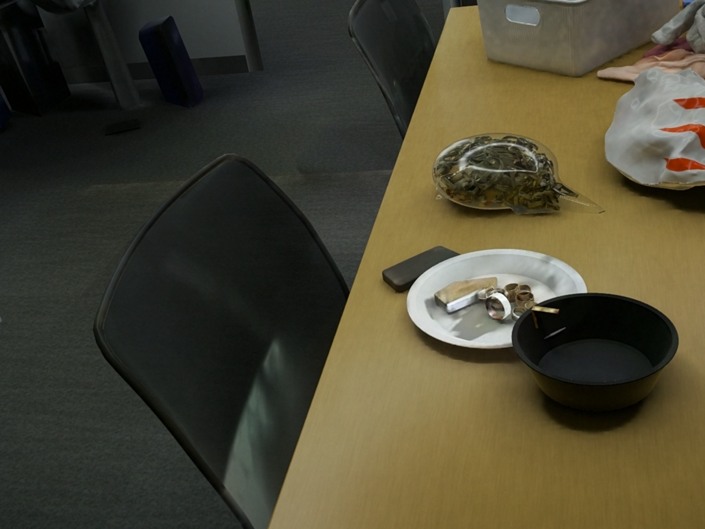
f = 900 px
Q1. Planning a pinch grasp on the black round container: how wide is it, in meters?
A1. 0.168 m.

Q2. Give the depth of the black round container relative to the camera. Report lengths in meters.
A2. 1.040 m.

